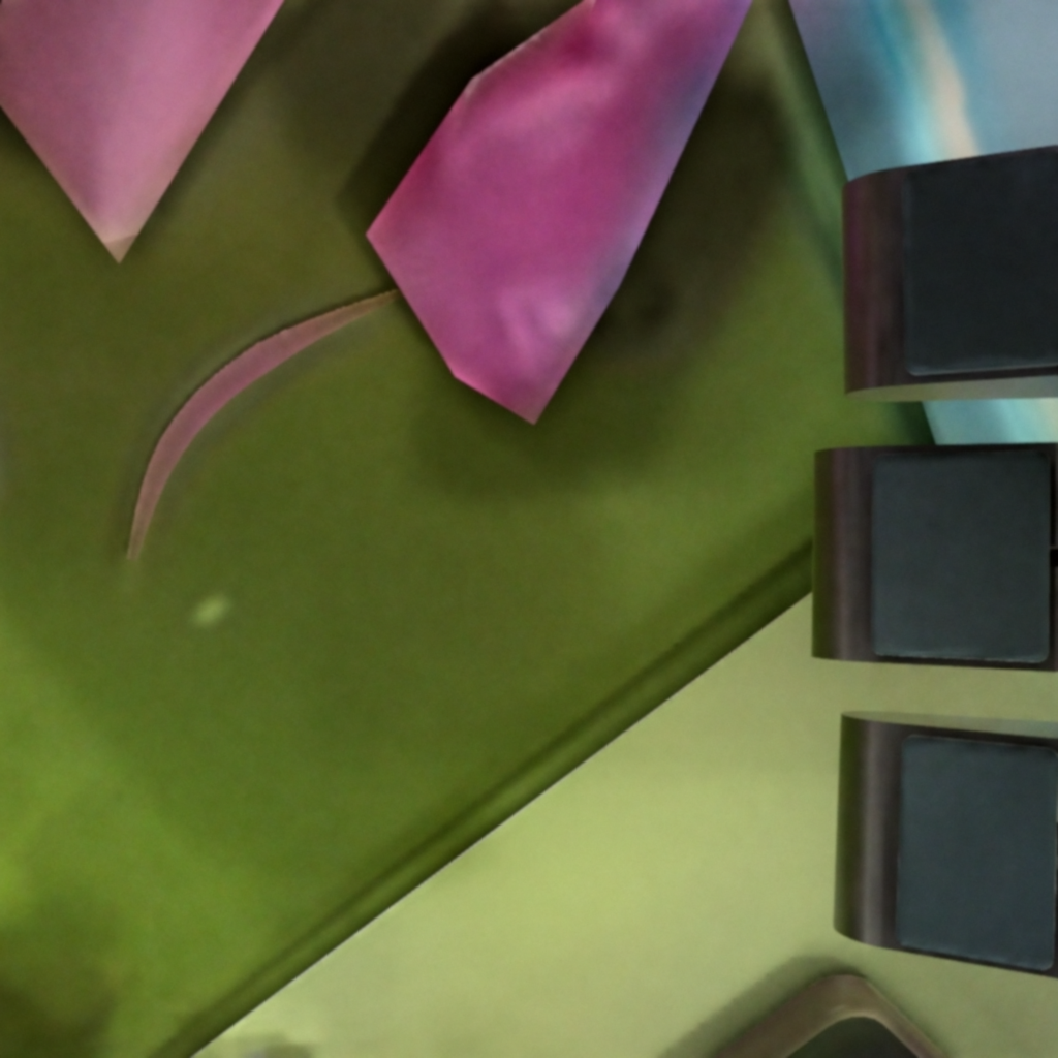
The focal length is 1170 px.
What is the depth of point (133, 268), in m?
0.17
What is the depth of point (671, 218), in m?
0.18
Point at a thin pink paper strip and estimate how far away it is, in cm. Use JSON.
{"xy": [207, 399], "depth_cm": 17.8}
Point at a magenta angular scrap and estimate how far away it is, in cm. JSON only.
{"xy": [543, 156], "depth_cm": 15.4}
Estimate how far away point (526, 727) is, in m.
0.21
